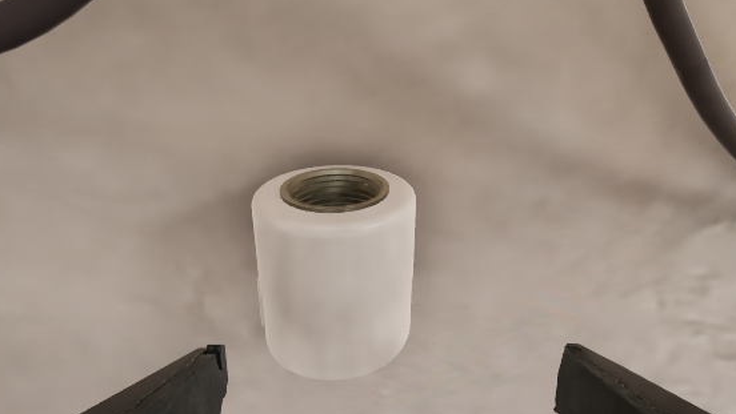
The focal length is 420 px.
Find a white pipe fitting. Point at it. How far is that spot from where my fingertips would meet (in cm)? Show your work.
Where the fingertips would meet: at (389, 373), depth ≈ 8.3 cm
White pipe fitting: at (358, 297), depth ≈ 9.6 cm
Ahead = object depth − fingertip depth = 9.6 − 8.3 = 1.3 cm
Right of the fingertips ≈ -0.7 cm
Down from the fingertips ≈ -1.1 cm
Total distance = √(ahead² + right² + down²) = √(1.3² + (-0.7)² + (-1.1)²) = 1.8 cm
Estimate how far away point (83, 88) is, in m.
0.120
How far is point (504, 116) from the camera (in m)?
0.126
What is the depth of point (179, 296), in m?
0.144
